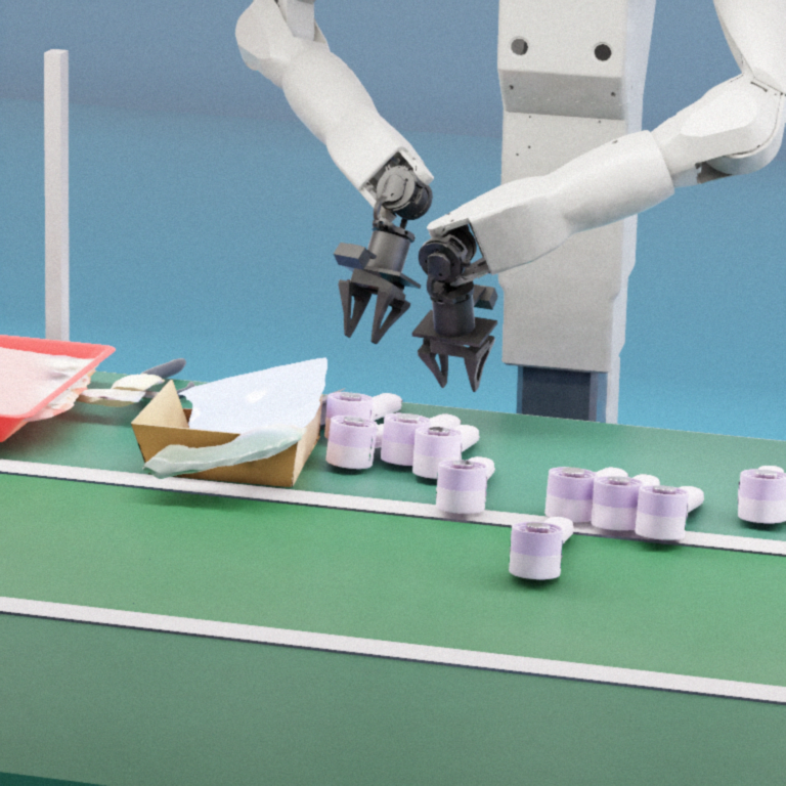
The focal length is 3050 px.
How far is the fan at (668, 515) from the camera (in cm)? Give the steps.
Real span ≈ 7.0 cm
Opposite edges: (668, 540), (670, 486)
Span in pixels = √((670 - 668)² + (540 - 486)²) = 54 px
Distance from the camera = focal length · real span / span in pixels = 3050 · 7.0 / 54 = 395.4 cm
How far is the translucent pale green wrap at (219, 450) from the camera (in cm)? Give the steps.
Real span ≈ 21.5 cm
Opposite edges: (143, 466), (303, 434)
Span in pixels = √((303 - 143)² + (466 - 434)²) = 163 px
Distance from the camera = focal length · real span / span in pixels = 3050 · 21.5 / 163 = 402.3 cm
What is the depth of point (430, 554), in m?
3.85
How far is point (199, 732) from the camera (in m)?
3.34
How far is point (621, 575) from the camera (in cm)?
379.0
